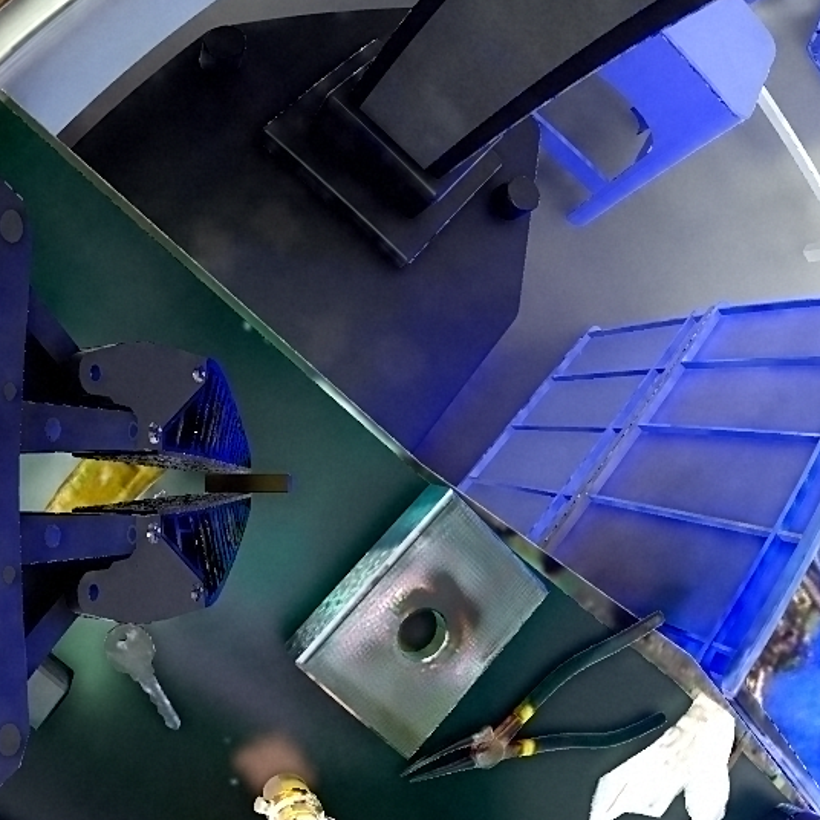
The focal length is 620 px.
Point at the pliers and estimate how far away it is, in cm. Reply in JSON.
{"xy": [494, 747], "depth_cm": 32.1}
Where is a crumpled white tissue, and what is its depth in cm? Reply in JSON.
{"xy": [709, 735], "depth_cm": 40.7}
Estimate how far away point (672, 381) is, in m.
0.860
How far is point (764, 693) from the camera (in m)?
0.885
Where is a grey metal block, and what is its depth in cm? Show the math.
Position in the image: (400, 608)
Edge pixels: (342, 706), (495, 535)
Size in the image = sqrt((495 - 342)**2 + (706 - 535)**2) = 229 px
True size ~ 10.3 cm
Depth = focal length * true size / size in the image = 620 * 10.3 / 229 = 27.9 cm
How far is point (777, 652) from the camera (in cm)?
91.7
